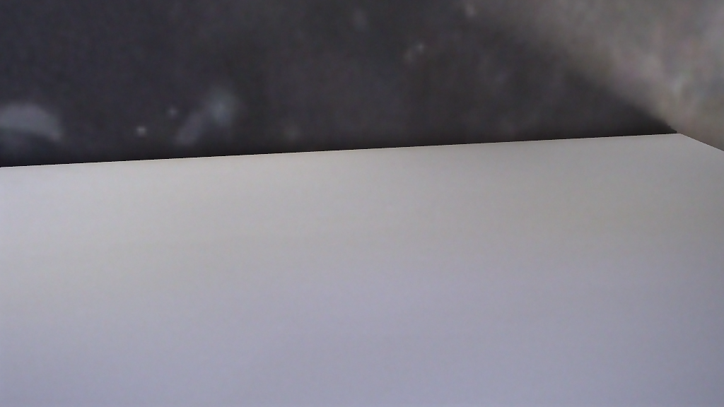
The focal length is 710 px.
Seen from the camera, the spot at pixel (x=317, y=192) lies at a depth of 91 mm.
Of the spot at pixel (x=2, y=188) and the spot at pixel (x=343, y=278), the more remote from the camera is the spot at pixel (x=2, y=188).
Relative to the camera, the spot at pixel (x=242, y=239) sits at a depth of 73 mm.
The spot at pixel (x=253, y=202) is at a depth of 88 mm.
The image puts the spot at pixel (x=705, y=223) at a depth of 73 mm.
